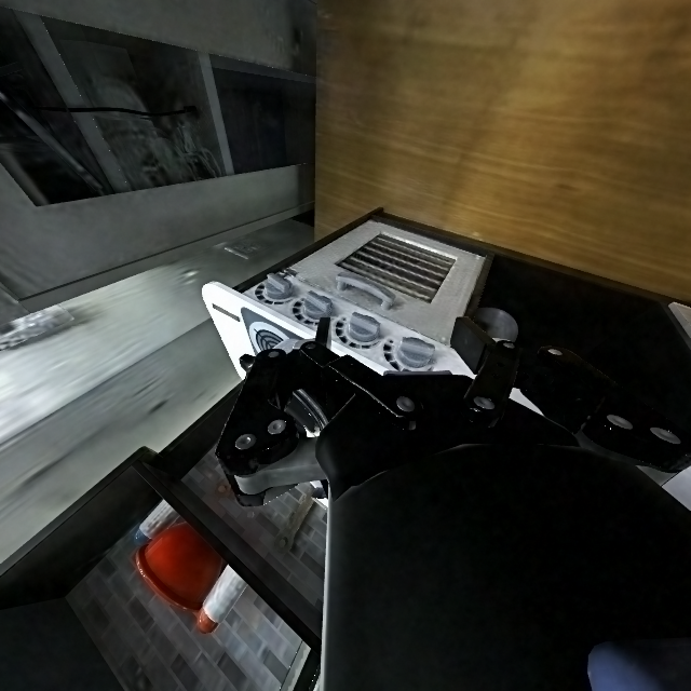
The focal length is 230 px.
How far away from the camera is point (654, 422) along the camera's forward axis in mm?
70

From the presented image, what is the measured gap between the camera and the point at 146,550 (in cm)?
27.2

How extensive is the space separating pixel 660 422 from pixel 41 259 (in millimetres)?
694

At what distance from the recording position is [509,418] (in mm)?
75

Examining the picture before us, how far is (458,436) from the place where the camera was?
0.226 ft

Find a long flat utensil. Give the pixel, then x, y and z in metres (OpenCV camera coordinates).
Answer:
[294,527], at (-0.081, 0.289, 0.357)

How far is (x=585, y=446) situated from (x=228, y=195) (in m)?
0.766

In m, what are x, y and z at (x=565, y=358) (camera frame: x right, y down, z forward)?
(0.099, 0.006, 0.102)

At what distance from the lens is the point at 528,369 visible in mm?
110

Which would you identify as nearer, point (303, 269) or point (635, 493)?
point (635, 493)

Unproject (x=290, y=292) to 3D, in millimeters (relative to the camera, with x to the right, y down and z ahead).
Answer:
(-80, -79, 331)

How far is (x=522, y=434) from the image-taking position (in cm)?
7.0

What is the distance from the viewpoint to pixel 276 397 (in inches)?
3.67

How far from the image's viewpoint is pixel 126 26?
0.346m

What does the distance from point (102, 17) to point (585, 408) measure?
71.1 centimetres

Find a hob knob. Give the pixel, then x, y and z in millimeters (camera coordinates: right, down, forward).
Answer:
(414,354), at (80, 11, 262)

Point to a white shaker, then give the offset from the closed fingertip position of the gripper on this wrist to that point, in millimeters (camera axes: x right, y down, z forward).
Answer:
(231,584), offset (-165, 296, 94)

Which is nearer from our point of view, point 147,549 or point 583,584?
point 583,584

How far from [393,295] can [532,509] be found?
1.030 feet
